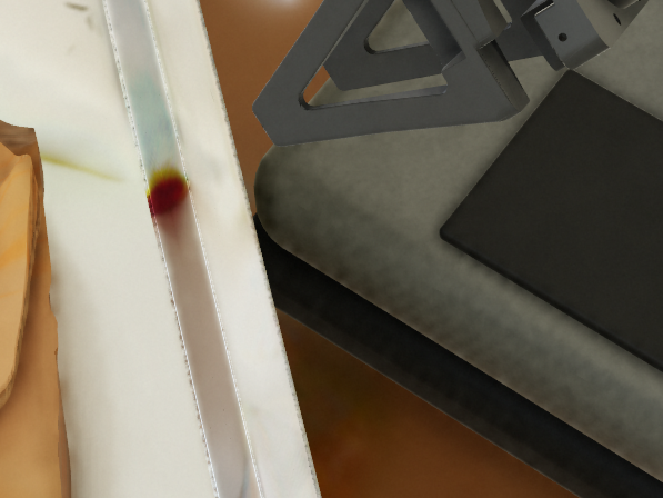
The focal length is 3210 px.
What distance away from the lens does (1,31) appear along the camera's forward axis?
46.46 inches

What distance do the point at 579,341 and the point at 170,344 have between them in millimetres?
899

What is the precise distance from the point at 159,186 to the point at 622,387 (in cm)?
87.4

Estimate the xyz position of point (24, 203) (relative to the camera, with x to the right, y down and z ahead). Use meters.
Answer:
(-0.098, -0.014, 1.031)

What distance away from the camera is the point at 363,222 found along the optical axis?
2037 mm

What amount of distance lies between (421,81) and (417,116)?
3.838 ft

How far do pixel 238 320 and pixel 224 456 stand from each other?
4.9 cm

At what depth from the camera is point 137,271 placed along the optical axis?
1.128 m

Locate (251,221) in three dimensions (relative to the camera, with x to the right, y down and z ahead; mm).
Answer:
(-28, -10, 1125)

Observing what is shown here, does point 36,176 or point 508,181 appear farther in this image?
point 508,181

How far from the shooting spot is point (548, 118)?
6.746 ft

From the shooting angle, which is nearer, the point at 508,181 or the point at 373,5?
the point at 373,5

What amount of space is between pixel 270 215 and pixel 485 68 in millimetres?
1177

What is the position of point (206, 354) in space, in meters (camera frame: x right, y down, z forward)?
(-0.043, 0.036, 1.106)

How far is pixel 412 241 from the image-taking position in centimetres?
202.7

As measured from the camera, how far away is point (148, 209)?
3.742ft

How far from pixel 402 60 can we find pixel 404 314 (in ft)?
3.428

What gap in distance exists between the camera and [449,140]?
2.059 meters

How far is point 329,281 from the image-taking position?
2.111 m

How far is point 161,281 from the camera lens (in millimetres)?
1126
